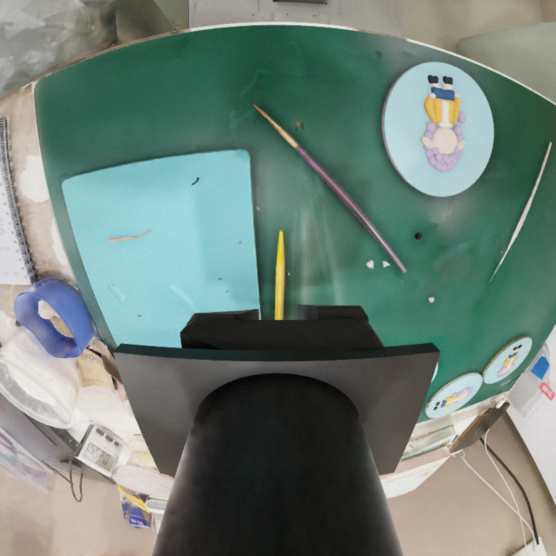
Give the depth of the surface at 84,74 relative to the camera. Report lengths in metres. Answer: The depth is 0.113 m.
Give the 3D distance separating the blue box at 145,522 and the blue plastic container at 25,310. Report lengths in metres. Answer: I'd say 0.544 m.
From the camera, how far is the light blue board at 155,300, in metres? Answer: That's 0.193 m.
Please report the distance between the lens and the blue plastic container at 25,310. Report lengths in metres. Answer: 0.185 m from the camera.
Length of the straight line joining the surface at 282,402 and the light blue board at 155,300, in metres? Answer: Estimated: 0.160 m.
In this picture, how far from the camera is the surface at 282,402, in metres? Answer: Its depth is about 0.063 m.
